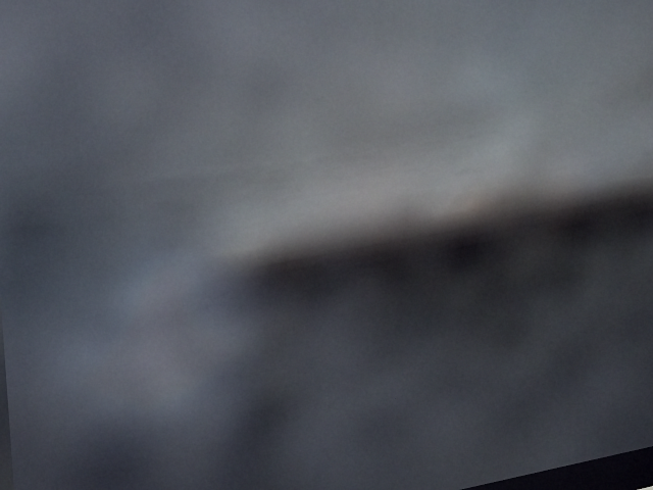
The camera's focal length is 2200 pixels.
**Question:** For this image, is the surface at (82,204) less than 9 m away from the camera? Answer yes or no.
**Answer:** yes

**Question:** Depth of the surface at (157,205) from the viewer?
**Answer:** 4.15 m

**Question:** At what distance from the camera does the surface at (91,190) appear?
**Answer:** 4.08 m

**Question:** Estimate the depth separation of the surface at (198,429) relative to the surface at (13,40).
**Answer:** 0.66 m

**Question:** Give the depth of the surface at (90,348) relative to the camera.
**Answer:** 4.29 m

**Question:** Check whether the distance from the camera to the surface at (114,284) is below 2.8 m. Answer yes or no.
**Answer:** no

